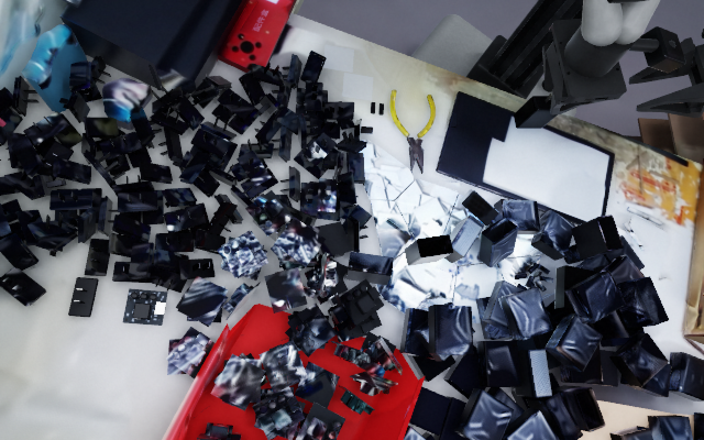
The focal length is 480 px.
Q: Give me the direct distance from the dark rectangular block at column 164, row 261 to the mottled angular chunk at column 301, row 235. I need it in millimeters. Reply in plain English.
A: My estimate is 156 mm.
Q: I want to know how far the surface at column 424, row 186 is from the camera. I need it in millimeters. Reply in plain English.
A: Maybe 648 mm.
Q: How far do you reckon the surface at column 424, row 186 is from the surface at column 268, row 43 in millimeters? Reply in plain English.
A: approx 286 mm
